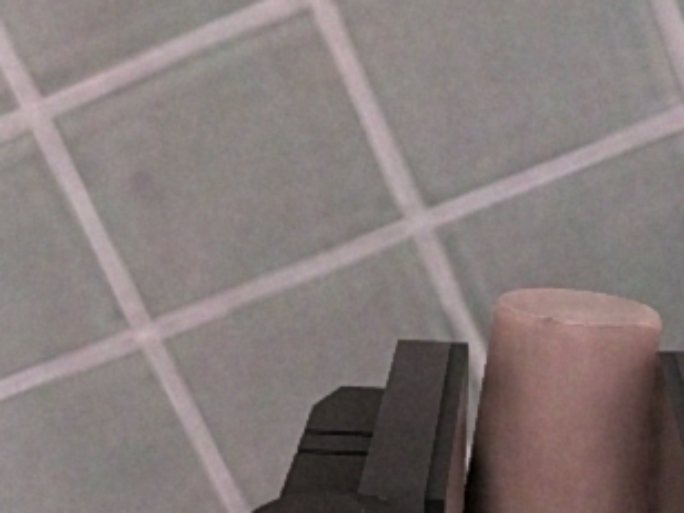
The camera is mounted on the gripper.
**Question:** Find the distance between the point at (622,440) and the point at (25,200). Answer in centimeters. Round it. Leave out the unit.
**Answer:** 14

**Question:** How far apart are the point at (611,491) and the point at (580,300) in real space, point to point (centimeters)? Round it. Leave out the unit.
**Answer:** 2

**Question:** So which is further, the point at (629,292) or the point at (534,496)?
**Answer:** point at (629,292)

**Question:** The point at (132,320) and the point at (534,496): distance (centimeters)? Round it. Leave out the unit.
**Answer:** 13

